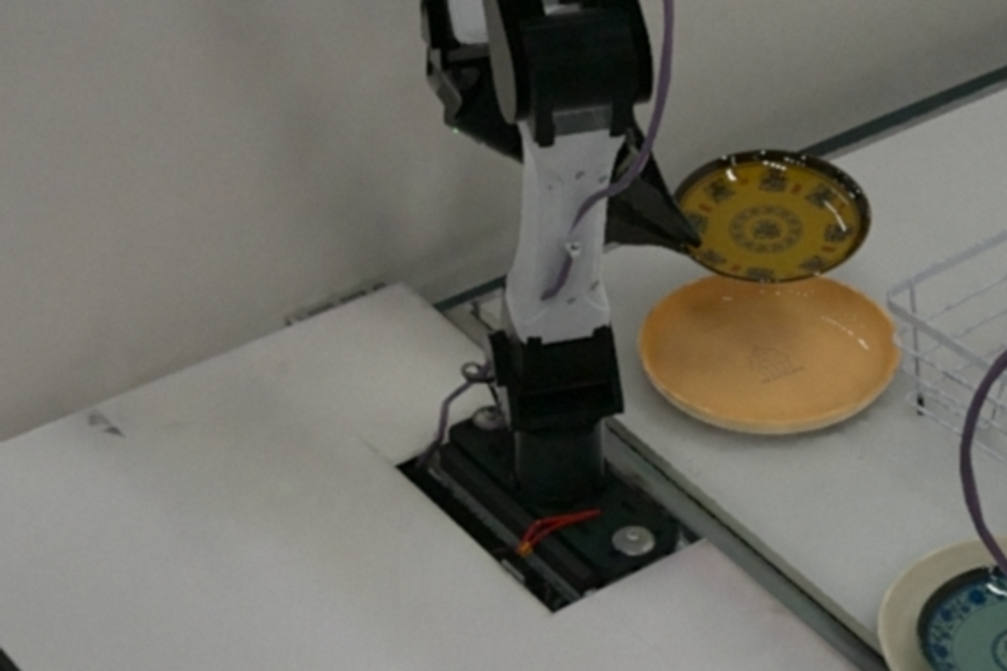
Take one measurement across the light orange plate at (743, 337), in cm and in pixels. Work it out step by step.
True span ≈ 19.6 cm
Opposite edges: (639, 351), (899, 355)
Span in pixels = sqrt((899 - 639)^2 + (355 - 351)^2) = 260 px
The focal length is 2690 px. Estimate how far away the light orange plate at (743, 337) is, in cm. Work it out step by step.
Depth = focal length * true span / span in pixels = 2690 * 19.6 / 260 = 202.8 cm
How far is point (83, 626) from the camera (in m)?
1.83
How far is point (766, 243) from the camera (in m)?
1.99
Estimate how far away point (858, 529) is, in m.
1.90
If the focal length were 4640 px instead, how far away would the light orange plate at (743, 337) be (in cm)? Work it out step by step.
Depth = focal length * true span / span in pixels = 4640 * 19.6 / 260 = 349.8 cm
